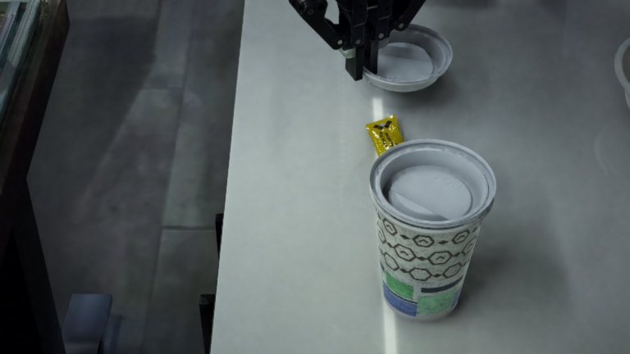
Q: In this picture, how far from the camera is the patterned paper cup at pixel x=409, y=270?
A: 75 centimetres.
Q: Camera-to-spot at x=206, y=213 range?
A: 209 centimetres.
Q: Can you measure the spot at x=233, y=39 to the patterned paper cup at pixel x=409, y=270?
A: 186 centimetres.
